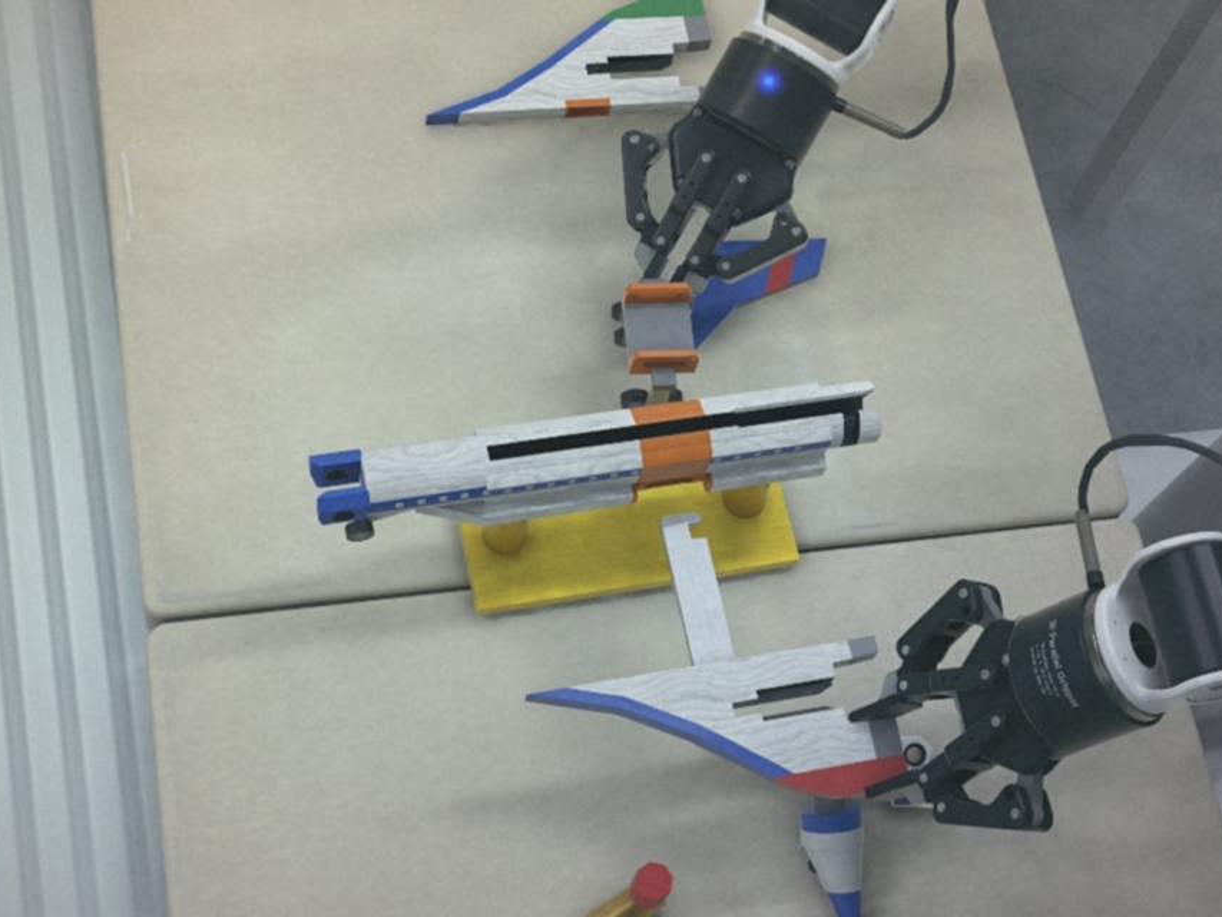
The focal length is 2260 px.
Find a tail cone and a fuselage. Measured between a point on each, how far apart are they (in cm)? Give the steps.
Tail cone: pixel (833, 846), depth ~ 128.2 cm
Fuselage: pixel (777, 430), depth ~ 127.1 cm
Gap in the image plane ~ 23.8 cm
Depth gap = 128.2 - 127.1 = 1.1 cm
Straight-line distance = sqrt(gap in the image plane**2 + depth gap**2) = sqrt(23.8**2 + 1.1**2) = 23.8 cm
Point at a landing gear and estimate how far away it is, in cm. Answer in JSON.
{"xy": [659, 333], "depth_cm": 135.4}
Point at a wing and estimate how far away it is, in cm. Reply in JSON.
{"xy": [669, 707], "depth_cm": 122.9}
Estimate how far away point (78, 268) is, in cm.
143.8
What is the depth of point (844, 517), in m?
1.408
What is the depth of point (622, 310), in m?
1.404
